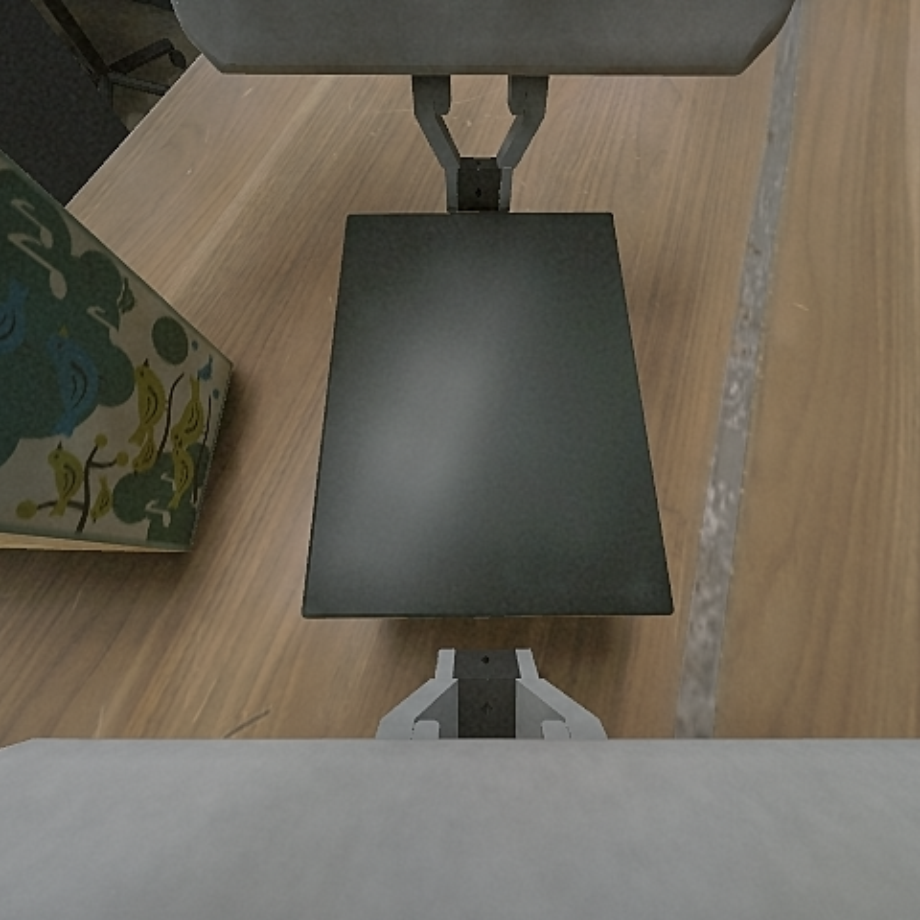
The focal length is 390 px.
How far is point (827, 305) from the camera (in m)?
0.25
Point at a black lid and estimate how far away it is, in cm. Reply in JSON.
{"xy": [505, 370], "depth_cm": 14.3}
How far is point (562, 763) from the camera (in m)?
0.07
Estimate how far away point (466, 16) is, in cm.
12.6
